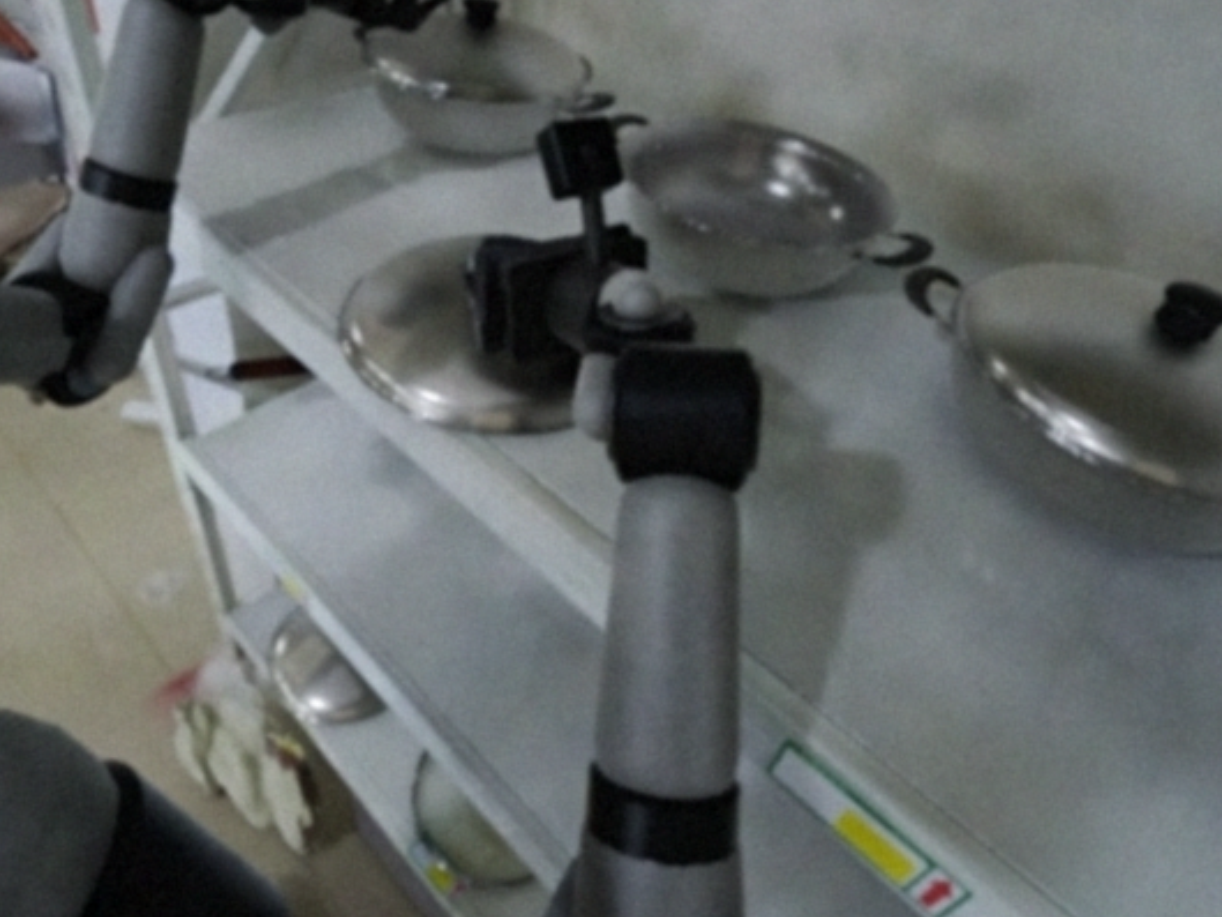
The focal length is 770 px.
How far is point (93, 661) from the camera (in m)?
1.54
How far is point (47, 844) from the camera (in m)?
0.15
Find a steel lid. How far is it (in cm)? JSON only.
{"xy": [1190, 354], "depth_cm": 47.9}
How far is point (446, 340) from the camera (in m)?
0.53
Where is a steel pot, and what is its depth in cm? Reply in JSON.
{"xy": [781, 239], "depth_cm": 76.5}
